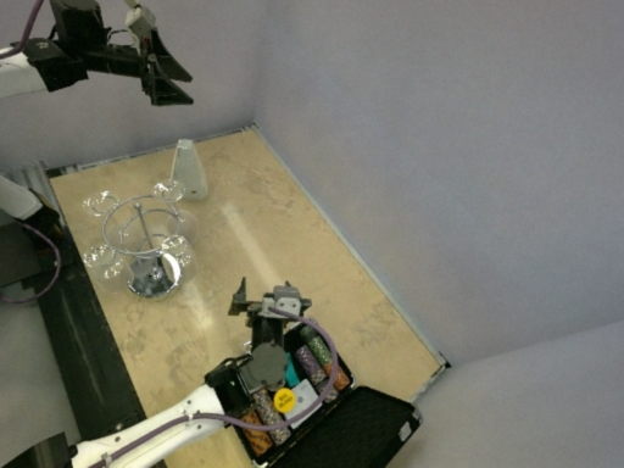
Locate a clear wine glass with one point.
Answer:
(178,246)

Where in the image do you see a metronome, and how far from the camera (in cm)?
(194, 187), 94.9 cm

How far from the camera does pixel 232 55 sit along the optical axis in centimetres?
101.8

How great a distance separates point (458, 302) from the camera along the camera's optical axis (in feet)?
2.61

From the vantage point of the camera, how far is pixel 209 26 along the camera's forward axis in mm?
905

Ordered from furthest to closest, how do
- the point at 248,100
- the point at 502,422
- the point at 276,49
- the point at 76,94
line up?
the point at 248,100, the point at 276,49, the point at 76,94, the point at 502,422

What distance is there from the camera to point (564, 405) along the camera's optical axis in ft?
1.43

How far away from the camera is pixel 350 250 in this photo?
41.77 inches

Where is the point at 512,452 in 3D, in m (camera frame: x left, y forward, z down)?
(-0.282, 0.423, 0.308)

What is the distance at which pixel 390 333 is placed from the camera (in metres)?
0.91

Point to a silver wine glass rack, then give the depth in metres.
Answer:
(151,268), 0.788 metres

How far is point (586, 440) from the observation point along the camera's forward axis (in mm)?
358

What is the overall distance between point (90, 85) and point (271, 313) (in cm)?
86.4

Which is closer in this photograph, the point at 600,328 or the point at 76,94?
the point at 600,328

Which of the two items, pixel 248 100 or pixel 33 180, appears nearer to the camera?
pixel 33 180

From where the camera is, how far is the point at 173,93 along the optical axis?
65.3cm

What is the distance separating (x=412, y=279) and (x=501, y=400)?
0.38 meters

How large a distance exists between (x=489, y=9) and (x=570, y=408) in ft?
2.09

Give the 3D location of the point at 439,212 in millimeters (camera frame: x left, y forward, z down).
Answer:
(-313, 738, -52)

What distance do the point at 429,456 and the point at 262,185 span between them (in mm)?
895
